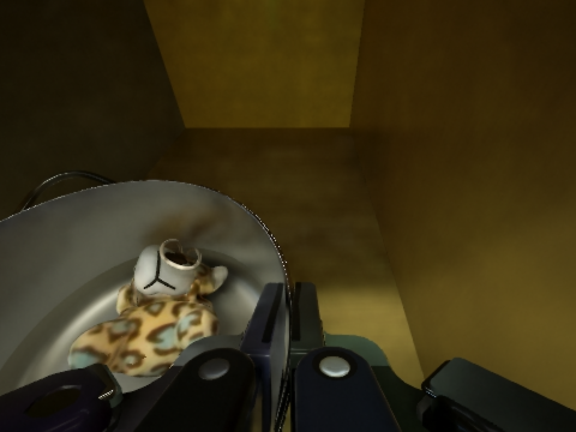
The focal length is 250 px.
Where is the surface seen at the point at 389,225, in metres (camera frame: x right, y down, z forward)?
(0.085, 0.007, 0.202)

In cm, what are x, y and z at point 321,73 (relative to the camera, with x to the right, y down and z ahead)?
(4.7, -19.4, 34.1)

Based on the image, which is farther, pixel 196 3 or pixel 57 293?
pixel 196 3

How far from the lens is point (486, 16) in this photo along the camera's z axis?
0.092 meters

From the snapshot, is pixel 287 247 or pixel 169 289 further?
pixel 287 247

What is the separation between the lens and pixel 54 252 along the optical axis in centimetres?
11.9

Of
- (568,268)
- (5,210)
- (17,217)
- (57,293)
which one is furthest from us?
(5,210)

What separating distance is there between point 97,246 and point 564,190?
18.1 centimetres

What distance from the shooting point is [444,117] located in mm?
121

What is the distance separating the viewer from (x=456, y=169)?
111 mm

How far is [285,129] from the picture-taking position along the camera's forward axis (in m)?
0.392

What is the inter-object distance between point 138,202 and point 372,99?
235mm

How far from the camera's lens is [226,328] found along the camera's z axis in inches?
5.12

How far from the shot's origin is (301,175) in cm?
29.7

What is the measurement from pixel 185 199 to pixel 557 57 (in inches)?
5.40

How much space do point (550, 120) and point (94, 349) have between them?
162mm

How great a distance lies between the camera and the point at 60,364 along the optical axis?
0.125 metres

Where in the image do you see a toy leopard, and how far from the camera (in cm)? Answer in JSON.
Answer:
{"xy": [123, 342], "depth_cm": 10.0}
